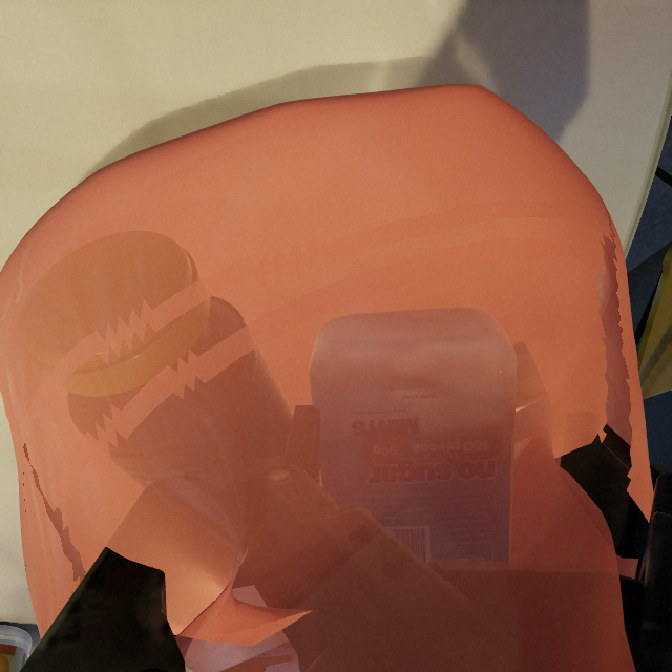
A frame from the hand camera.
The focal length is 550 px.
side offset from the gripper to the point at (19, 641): Left 0.211 metres
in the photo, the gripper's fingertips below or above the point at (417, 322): Below
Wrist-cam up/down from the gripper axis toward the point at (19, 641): Down
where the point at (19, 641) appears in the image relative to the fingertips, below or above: Below
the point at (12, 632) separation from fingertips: 0.291 metres
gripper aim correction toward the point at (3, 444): Left 0.149 metres, down 0.018 metres
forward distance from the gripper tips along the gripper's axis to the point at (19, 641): 0.098 metres
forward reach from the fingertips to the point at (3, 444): 0.024 metres
